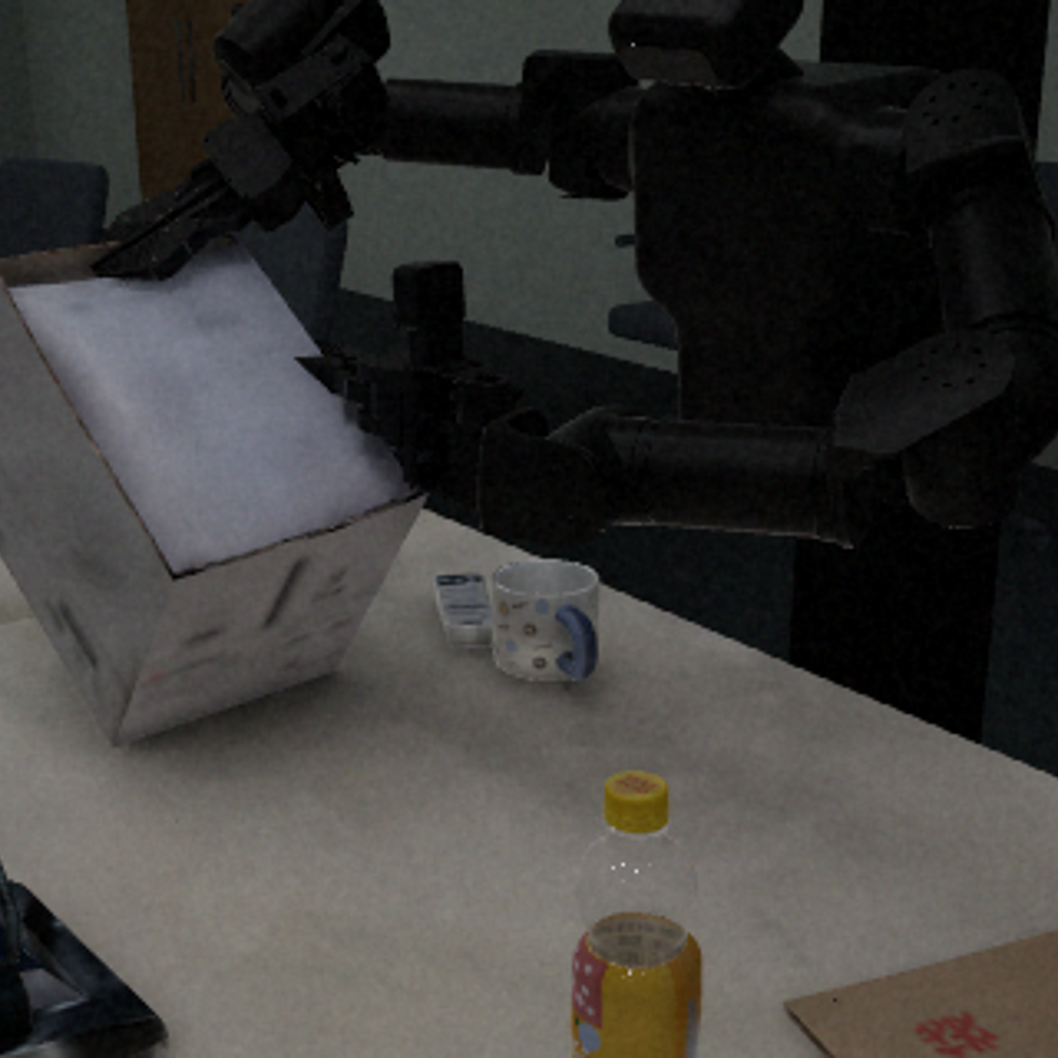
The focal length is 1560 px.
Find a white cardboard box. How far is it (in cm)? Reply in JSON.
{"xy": [114, 590], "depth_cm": 116.2}
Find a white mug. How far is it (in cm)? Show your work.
Pixel: (563, 606)
Edge pixels: (492, 619), (597, 619)
Apparent span = 597 - 492 = 105 px
Physical span: about 9.1 cm
Distance = focal length * physical span / apparent span = 1560 * 9.1 / 105 = 135.2 cm
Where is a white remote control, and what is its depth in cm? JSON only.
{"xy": [467, 610], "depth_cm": 145.8}
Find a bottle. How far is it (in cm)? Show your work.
Pixel: (652, 947)
Edge pixels: (585, 935), (690, 935)
Apparent span = 690 - 585 = 105 px
Physical span: about 4.8 cm
Distance = focal length * physical span / apparent span = 1560 * 4.8 / 105 = 71.3 cm
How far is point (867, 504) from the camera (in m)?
1.073
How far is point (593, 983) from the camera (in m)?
0.724
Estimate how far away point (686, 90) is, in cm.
139.8
